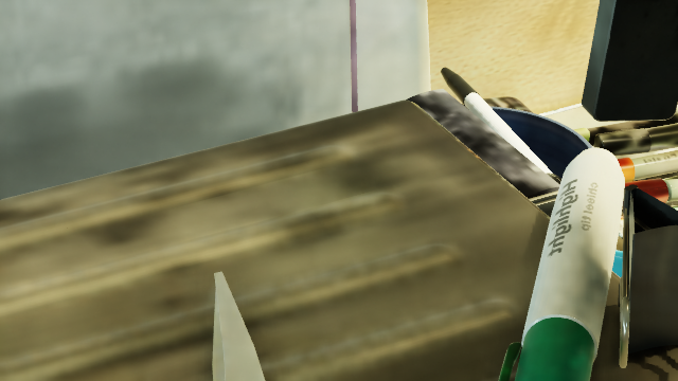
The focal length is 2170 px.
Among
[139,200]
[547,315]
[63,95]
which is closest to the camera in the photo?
[547,315]

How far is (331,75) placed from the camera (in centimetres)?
68.3

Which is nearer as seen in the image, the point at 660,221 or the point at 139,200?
the point at 660,221

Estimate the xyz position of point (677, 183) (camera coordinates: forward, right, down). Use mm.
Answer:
(1351, 211, -4)

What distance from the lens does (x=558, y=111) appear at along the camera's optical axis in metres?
1.422

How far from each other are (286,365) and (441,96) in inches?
5.55

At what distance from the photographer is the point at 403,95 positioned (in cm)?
69.7

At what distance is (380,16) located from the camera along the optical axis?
67.9 cm

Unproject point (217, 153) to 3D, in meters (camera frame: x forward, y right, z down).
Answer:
(0.572, -0.032, -0.010)

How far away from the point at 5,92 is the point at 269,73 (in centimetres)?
8.3

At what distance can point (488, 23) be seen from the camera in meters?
1.436

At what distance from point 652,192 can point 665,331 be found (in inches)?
33.91

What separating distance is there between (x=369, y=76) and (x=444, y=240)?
0.541ft

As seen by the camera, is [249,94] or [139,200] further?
[249,94]

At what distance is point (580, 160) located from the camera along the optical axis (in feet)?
1.765

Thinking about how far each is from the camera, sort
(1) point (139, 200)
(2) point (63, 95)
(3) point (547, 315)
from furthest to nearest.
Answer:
(2) point (63, 95), (1) point (139, 200), (3) point (547, 315)

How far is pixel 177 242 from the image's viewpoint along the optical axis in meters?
0.533

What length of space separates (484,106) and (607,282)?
50.3 centimetres

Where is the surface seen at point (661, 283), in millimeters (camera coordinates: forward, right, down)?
(482, 72, 21)

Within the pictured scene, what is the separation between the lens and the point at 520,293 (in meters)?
0.510

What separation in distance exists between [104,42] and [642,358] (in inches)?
8.95

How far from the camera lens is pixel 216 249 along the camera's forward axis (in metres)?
0.528

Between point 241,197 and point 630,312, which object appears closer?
point 630,312
